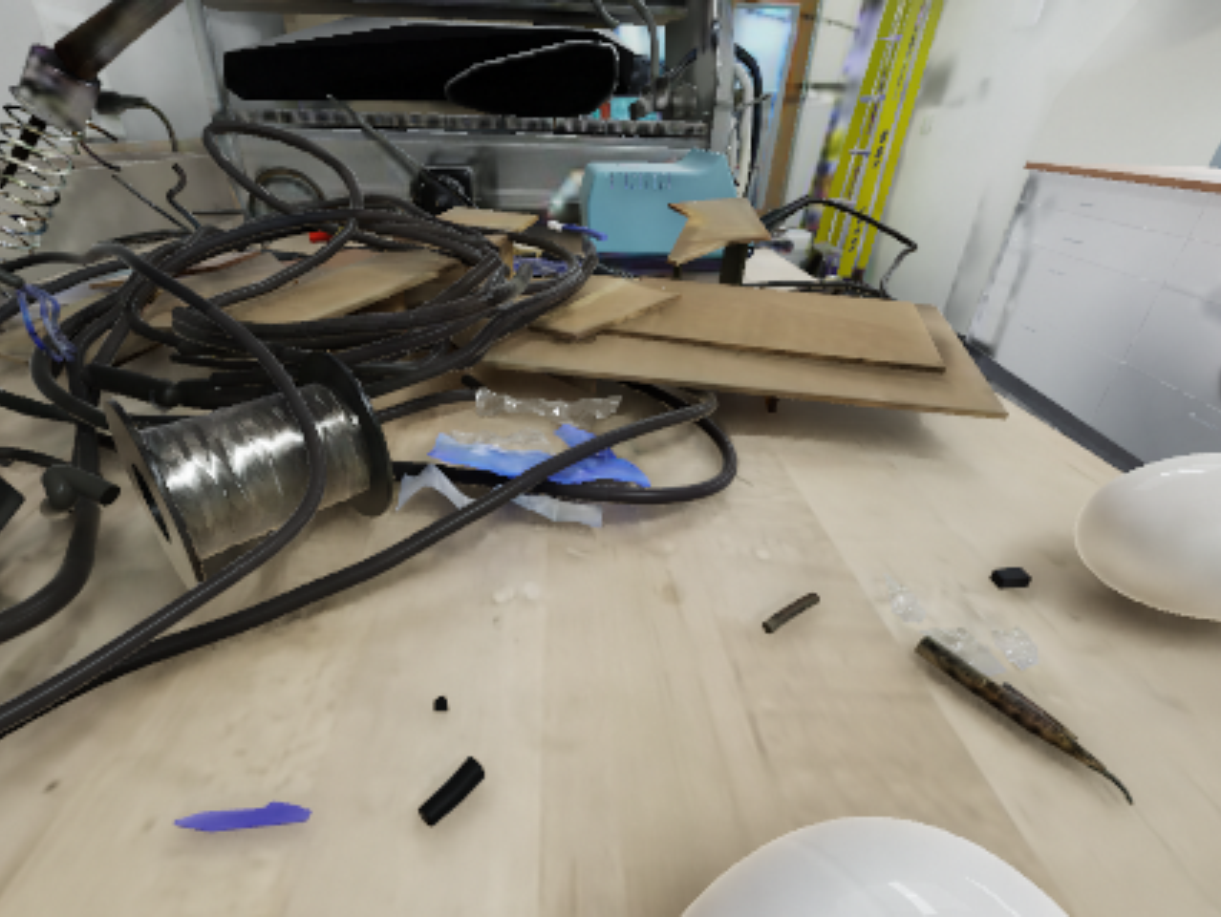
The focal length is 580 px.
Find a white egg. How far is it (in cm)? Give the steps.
Location: (1213, 545)
Opposite edges: (1186, 456), (1186, 616)
Span in the image = 616 - 456 = 160 px
True span ~ 4.2 cm
Depth = focal length * true span / span in the image = 580 * 4.2 / 160 = 15.2 cm
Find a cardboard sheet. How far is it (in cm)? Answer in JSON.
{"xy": [861, 339], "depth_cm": 26.2}
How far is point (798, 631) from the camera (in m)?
0.156
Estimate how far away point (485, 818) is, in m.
0.112
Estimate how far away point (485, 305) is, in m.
0.180
